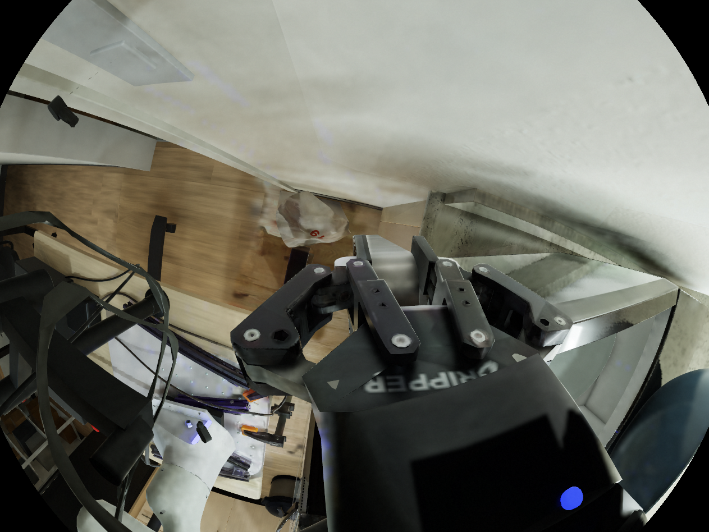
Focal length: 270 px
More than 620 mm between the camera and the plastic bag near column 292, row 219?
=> Yes
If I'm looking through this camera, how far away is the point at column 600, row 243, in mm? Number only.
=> 310
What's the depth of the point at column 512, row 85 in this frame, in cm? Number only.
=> 8.0
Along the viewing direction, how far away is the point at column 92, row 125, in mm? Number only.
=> 618
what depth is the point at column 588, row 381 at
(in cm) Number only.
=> 42.6
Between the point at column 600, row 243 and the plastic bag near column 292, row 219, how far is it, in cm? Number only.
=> 89.6
